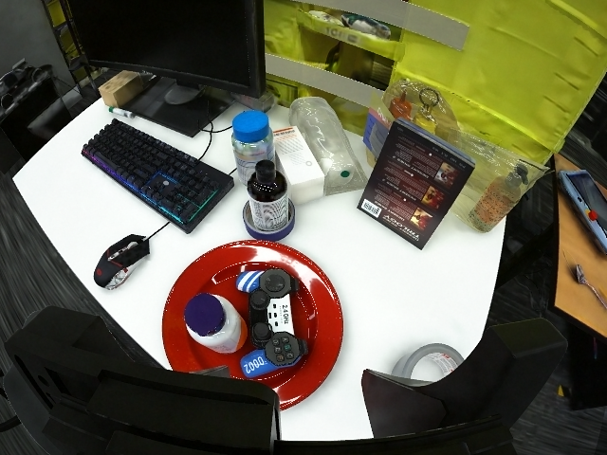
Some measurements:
### whats the distance to the dark case near [406, 188] from the gripper fingers
Roughly is fine. Write numbers in words.
Thirty-seven centimetres

### Under 90 centimetres from my fingertips to point [141, 297]?
Yes

### Identify the one nearer the gripper fingertips: point [213, 226] or point [328, 262].
Point [328, 262]

